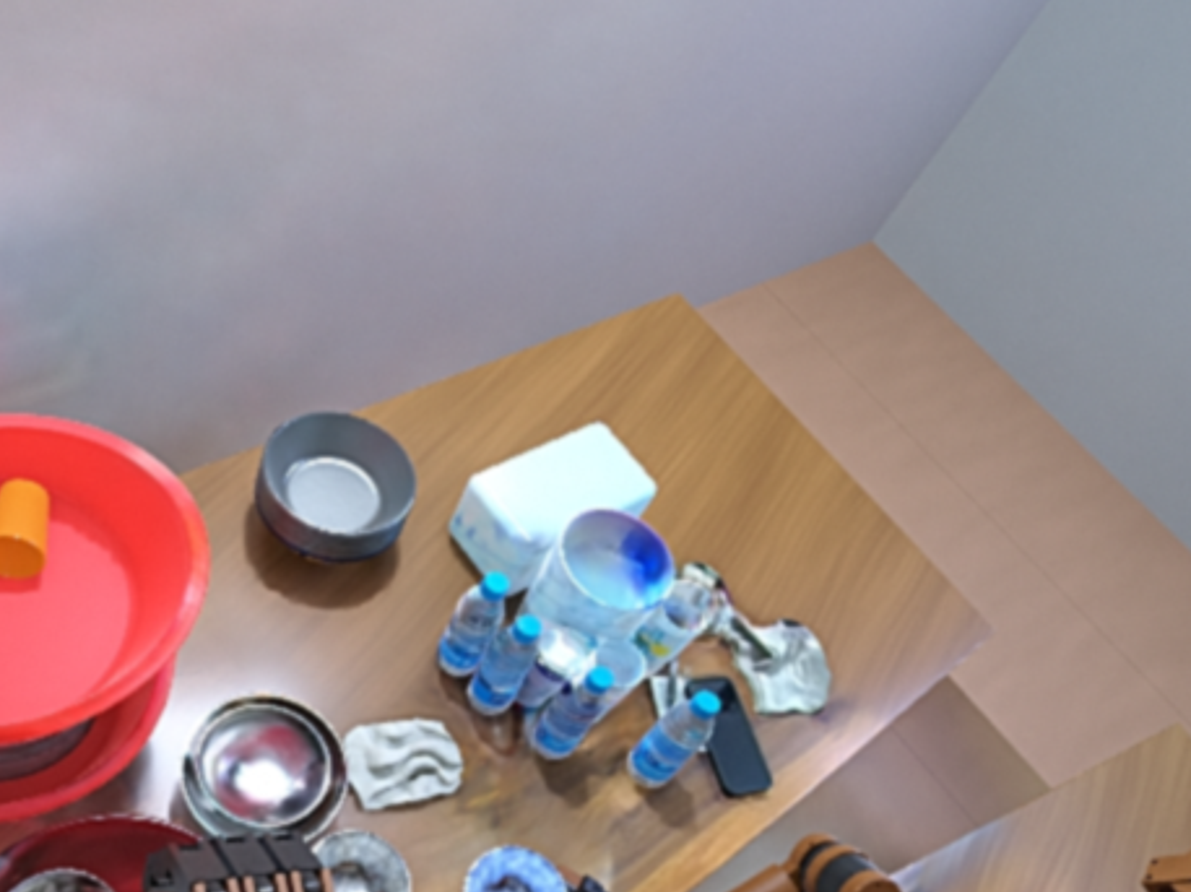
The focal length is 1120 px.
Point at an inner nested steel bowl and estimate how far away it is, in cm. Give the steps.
Pixel: (235, 763)
Edges: (195, 765), (332, 765)
Size in the image = 332 - 195 = 137 px
Real size ≈ 15.0 cm
Depth = focal length · real size / size in the image = 1120 · 15.0 / 137 = 122.6 cm
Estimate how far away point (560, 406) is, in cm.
174.6
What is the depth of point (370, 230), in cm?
198.9
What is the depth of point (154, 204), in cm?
163.3
